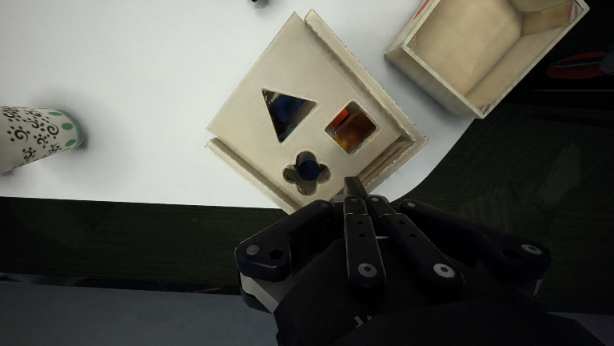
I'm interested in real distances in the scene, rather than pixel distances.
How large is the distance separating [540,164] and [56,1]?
5.647 feet

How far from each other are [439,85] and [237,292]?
156.3 centimetres

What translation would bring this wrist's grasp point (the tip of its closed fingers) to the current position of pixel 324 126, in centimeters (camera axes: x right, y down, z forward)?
(-1.9, -5.3, 2.2)

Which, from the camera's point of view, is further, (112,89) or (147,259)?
(147,259)

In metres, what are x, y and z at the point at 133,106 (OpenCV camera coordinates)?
(-0.254, -0.097, 0.318)

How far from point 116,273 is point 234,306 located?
0.841m

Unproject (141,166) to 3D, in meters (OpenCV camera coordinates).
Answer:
(-0.269, -0.010, 0.352)

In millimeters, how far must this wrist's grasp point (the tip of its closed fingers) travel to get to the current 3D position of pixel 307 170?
115

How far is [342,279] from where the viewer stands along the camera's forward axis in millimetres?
75

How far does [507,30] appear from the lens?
269mm

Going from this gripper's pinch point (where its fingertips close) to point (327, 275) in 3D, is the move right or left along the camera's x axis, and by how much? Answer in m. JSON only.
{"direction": "left", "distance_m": 0.027}

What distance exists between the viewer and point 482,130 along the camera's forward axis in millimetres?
1044

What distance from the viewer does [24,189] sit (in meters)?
0.372

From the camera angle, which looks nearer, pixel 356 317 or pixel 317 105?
pixel 356 317

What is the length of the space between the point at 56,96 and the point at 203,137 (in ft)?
0.702

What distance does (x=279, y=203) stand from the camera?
21.0 centimetres

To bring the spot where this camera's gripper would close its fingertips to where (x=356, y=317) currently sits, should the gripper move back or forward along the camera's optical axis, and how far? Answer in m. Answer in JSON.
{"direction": "back", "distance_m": 0.109}

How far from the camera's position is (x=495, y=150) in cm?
107.8

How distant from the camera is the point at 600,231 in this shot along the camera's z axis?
48.65 inches

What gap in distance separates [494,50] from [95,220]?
1851mm

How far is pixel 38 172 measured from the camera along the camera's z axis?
36.0cm

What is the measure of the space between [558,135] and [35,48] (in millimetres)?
1751

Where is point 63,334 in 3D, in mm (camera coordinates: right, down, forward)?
(-1268, 839, 1127)

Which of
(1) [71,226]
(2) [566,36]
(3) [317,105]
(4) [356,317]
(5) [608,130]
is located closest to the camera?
(4) [356,317]

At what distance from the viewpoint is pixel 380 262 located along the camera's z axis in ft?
0.242

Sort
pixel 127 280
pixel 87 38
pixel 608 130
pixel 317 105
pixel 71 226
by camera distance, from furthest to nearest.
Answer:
1. pixel 127 280
2. pixel 71 226
3. pixel 608 130
4. pixel 87 38
5. pixel 317 105

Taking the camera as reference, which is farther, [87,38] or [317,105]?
[87,38]
